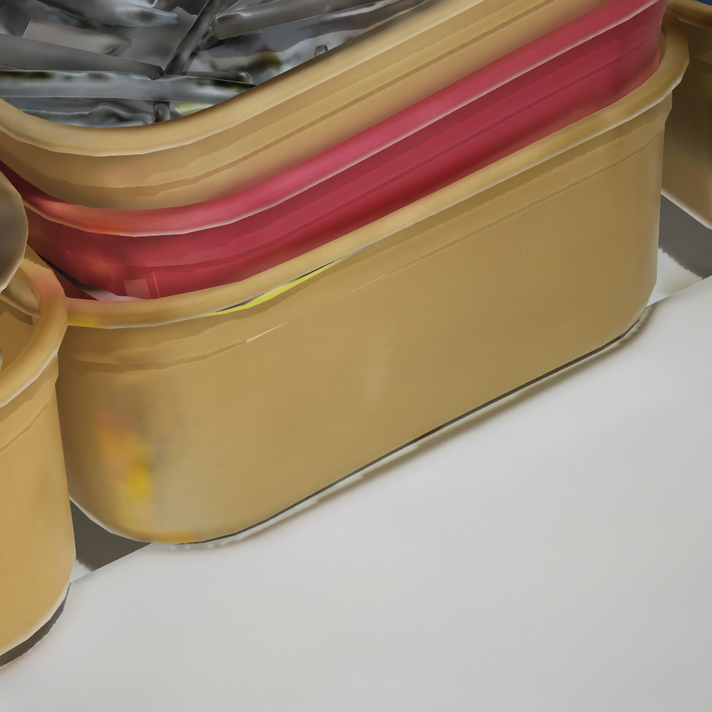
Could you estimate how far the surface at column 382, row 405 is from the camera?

About 59 cm

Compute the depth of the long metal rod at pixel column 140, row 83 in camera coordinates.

About 59 cm

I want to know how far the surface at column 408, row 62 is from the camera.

About 54 cm

